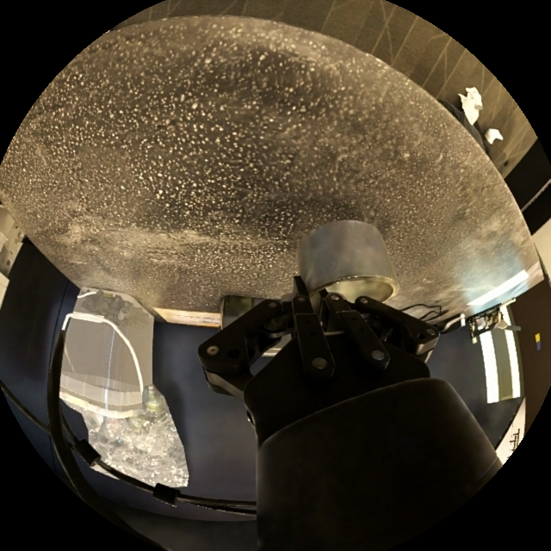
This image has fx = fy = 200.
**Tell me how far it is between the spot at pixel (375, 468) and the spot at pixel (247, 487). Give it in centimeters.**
67.2 centimeters

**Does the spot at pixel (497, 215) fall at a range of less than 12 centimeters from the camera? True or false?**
false

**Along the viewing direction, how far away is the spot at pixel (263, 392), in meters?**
0.066 meters

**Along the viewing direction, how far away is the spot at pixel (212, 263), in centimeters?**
26.1 centimeters

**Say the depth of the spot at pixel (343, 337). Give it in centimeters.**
9.4 centimeters

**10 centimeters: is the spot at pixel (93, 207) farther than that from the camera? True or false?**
true

